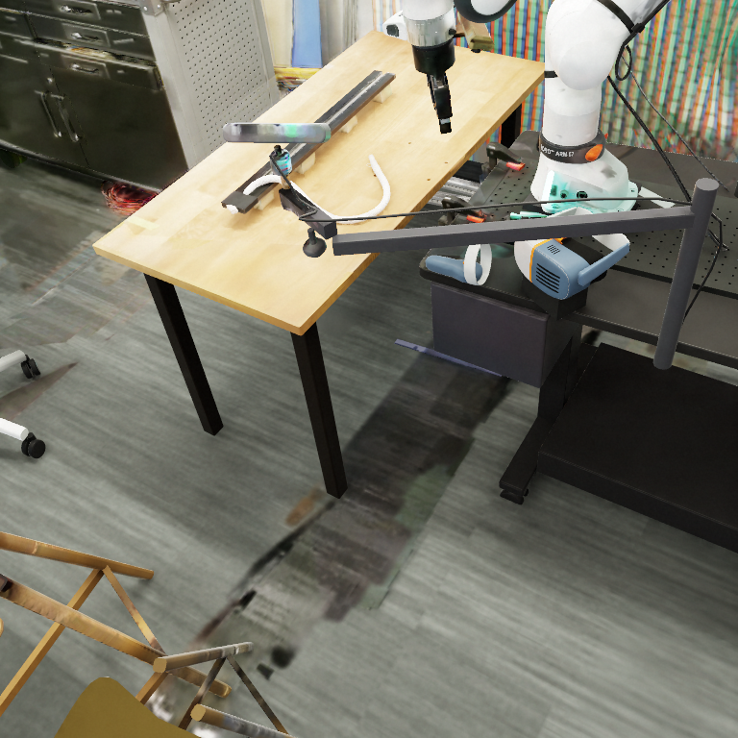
How far from the chair at [28, 444] is the hand controller at [451, 265]? -> It's about 1.44 m.
Any idea how far the box at [474, 335] is from the spot at [574, 400]? -> My estimate is 0.53 m.
What's the depth to the black grooved bar at [339, 118]? -> The camera is 2.03 m from the black grooved bar at [339, 118].
Please tell me whether the box at [474, 335] or the chair at [28, 444] is farther from the camera. -> The chair, I'd say.
